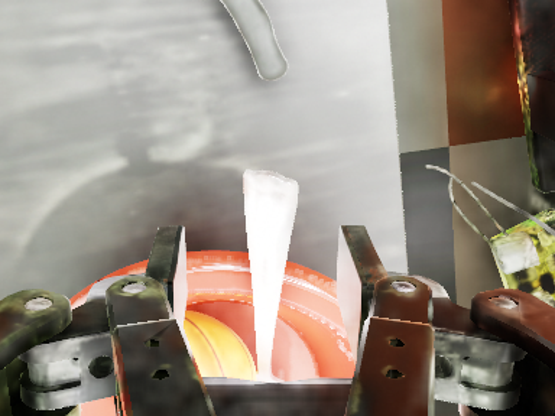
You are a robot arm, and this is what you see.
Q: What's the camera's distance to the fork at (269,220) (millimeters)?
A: Roughly 219 mm.
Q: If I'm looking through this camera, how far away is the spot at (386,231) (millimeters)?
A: Roughly 305 mm.
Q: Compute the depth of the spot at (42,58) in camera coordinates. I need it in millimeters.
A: Roughly 275 mm.
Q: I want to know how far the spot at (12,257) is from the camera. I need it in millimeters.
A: Roughly 301 mm.
